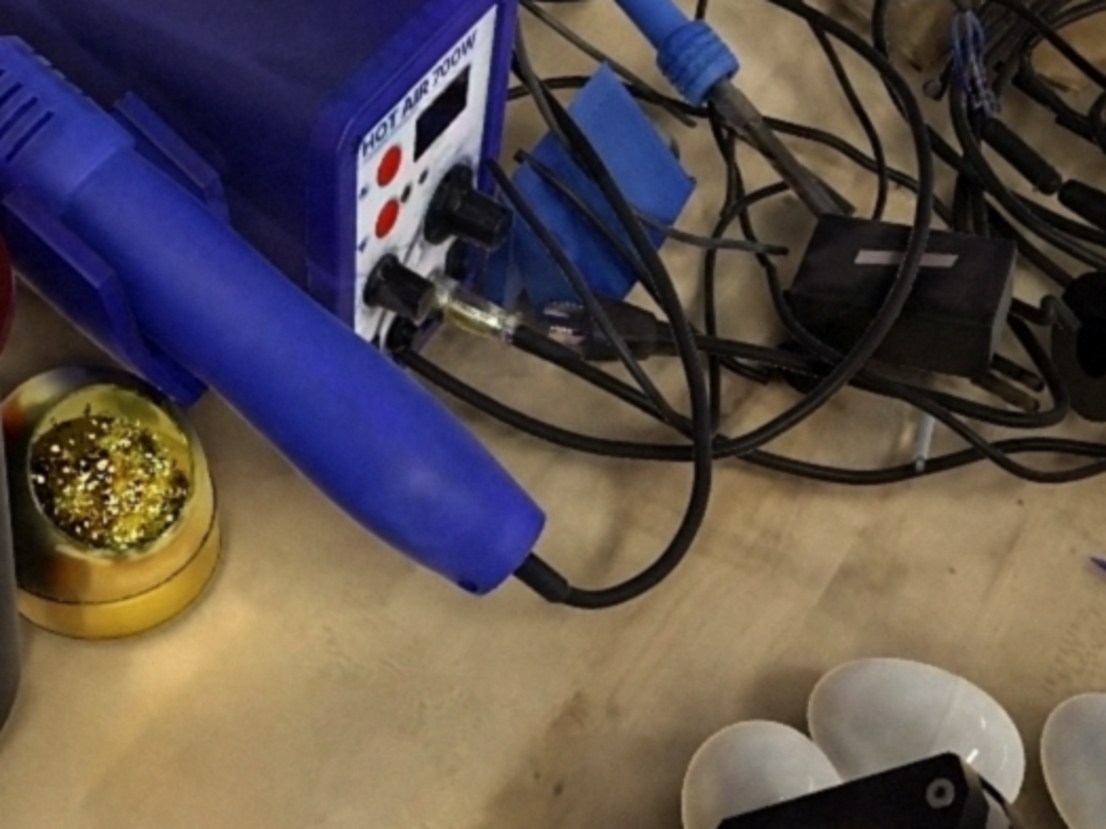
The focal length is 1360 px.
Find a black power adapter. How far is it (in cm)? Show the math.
Position in the image: (967, 313)
Edges: (956, 376), (1002, 238)
Size in pixels = sqrt((1002 - 956)**2 + (376 - 238)**2) = 145 px
True size ~ 5.0 cm
Depth = focal length * true size / size in pixels = 1360 * 5.0 / 145 = 46.9 cm
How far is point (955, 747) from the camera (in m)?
0.369
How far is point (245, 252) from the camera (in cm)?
34.4
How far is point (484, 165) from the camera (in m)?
0.444
